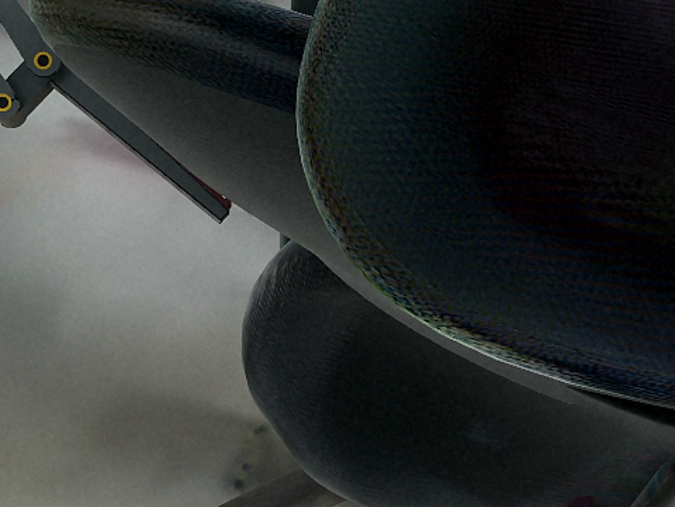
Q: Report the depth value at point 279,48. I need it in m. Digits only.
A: 0.471
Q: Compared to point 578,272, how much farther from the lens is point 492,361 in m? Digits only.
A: 0.363
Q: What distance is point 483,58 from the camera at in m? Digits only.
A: 0.390
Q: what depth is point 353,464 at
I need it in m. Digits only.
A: 0.971
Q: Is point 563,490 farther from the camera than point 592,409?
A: Yes
